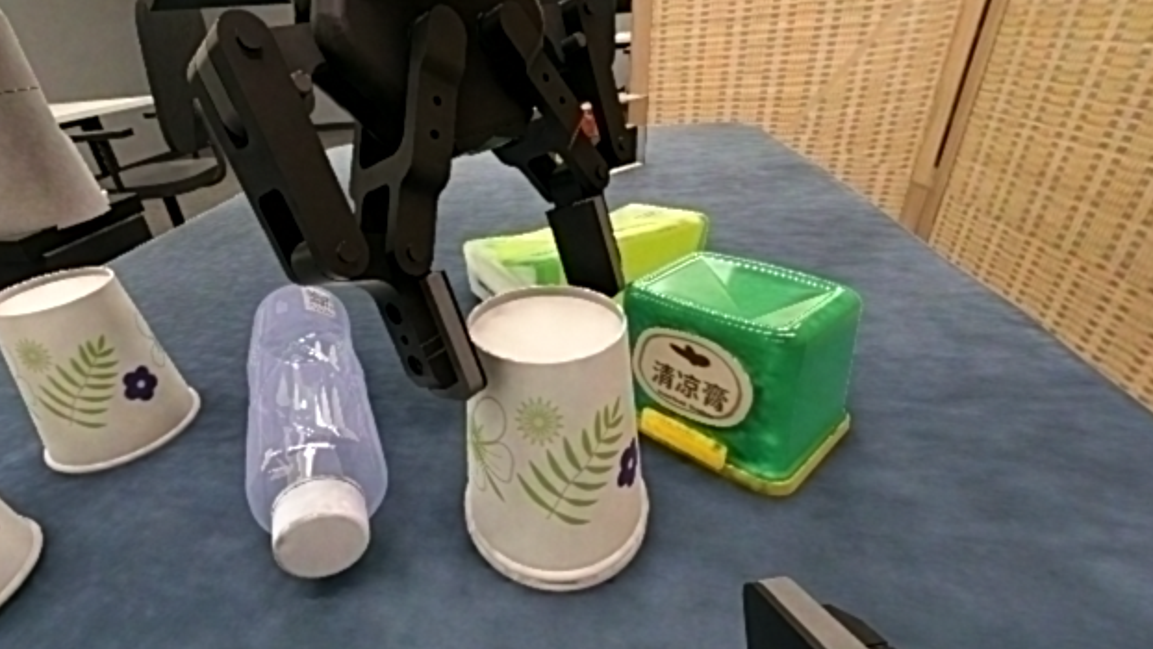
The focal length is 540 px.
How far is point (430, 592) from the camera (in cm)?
19.9
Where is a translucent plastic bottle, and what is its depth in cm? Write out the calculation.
Location: (332, 416)
Opposite edges: (248, 414), (366, 396)
Apparent size = √((366 − 248)² + (414 − 396)²) = 119 px
Physical size ≈ 4.9 cm
Depth = focal length × physical size / apparent size = 540 × 4.9 / 119 = 22.2 cm
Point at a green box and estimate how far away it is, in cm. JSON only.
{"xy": [718, 349], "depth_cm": 21.7}
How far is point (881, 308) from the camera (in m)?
0.343
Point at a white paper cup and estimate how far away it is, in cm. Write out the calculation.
Location: (529, 516)
Opposite edges: (557, 285), (557, 581)
Apparent size = 581 − 285 = 296 px
Physical size ≈ 10.6 cm
Depth = focal length × physical size / apparent size = 540 × 10.6 / 296 = 19.3 cm
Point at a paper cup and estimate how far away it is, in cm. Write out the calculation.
Location: (91, 366)
Opposite edges: (57, 272), (135, 459)
Apparent size = √((135 − 57)² + (459 − 272)²) = 203 px
Physical size ≈ 10.6 cm
Depth = focal length × physical size / apparent size = 540 × 10.6 / 203 = 28.2 cm
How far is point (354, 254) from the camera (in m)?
0.127
